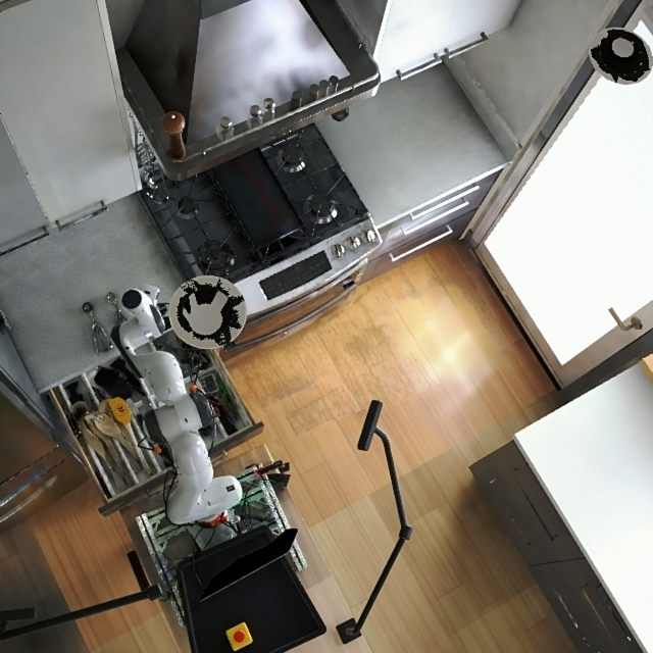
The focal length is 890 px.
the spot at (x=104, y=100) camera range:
8 ft.
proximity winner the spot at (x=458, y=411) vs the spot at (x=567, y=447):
The spot at (x=567, y=447).
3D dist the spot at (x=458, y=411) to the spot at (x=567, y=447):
3 ft.
